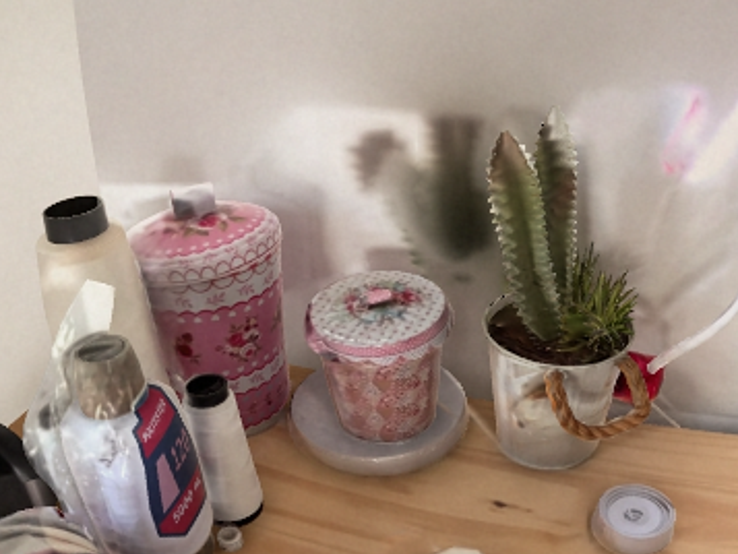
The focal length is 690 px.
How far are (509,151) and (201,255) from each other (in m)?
0.247

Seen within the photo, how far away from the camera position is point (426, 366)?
1.697ft

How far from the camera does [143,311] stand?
522 millimetres

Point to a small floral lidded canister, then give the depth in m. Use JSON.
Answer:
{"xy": [379, 311], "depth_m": 0.521}

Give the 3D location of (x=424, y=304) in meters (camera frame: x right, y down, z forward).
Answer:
(0.043, 0.021, 0.526)

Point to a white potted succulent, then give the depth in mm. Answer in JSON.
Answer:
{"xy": [550, 385], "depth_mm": 451}

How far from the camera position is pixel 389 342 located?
490mm

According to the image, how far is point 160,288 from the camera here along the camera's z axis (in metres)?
0.523

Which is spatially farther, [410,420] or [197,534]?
[410,420]

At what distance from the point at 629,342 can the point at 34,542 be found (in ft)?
1.442

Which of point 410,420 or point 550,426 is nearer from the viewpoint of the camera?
point 550,426

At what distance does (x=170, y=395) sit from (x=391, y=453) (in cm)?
19.3

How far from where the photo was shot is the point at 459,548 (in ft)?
1.414

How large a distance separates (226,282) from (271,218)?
8.1 centimetres

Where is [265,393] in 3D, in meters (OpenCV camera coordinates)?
(-0.092, 0.103, 0.595)

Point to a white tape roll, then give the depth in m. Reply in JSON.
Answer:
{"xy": [625, 509], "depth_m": 0.453}

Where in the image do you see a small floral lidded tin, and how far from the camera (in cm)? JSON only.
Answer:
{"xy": [366, 399], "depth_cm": 51.8}

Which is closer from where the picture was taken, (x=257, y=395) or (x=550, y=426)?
(x=550, y=426)

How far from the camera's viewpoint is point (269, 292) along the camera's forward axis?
22.21 inches

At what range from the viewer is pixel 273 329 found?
58.3 cm

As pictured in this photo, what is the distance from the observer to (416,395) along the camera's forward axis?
523mm

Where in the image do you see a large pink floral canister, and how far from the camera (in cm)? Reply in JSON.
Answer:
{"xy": [195, 253], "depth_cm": 51.7}
